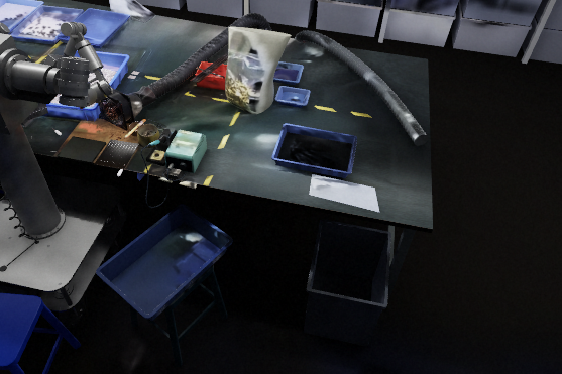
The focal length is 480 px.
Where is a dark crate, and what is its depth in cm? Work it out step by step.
Position in the image: (352, 310)
Endpoints: (338, 339), (360, 225)
Size in the image = sqrt((360 - 338)^2 + (339 - 225)^2) = 116 px
True size: about 54.2 cm
Distance from the camera = focal length * true size / size in the image = 480 * 54.2 / 116 = 224.3 cm
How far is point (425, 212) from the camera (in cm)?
190.5
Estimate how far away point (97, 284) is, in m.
2.435
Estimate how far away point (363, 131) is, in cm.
224.8
